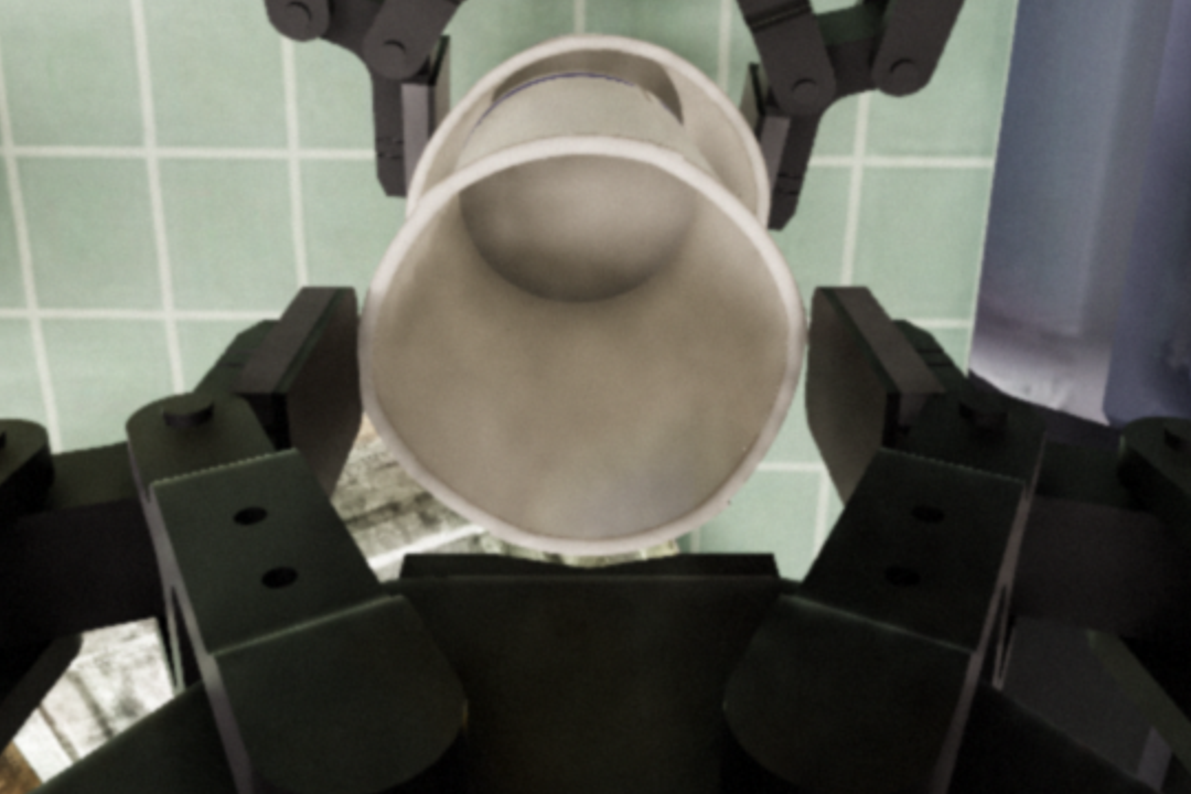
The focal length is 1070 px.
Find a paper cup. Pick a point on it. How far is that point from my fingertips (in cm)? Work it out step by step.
Where the fingertips would meet: pixel (584, 350), depth ≈ 15.5 cm
Paper cup: pixel (700, 336), depth ≈ 19.9 cm
Ahead = object depth - fingertip depth = 19.9 - 15.5 = 4.4 cm
Right of the fingertips ≈ 2.1 cm
Down from the fingertips ≈ 0.2 cm
Distance = √(ahead² + right² + down²) = √(4.4² + 2.1² + 0.2²) = 4.9 cm
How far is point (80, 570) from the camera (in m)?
0.104
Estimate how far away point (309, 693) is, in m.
0.061
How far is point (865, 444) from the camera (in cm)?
12.6
